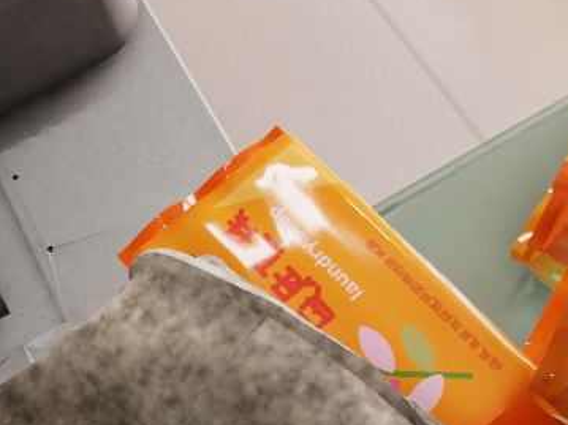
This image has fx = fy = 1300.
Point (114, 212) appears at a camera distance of 35.4 in.
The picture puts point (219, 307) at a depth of 12.8 in.
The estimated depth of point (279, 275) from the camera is 14.8 in.
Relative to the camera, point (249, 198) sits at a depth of 15.3 in.
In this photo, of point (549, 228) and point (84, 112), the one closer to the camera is point (549, 228).
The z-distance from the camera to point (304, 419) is 12.3 in.
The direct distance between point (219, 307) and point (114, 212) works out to 23.0 in.
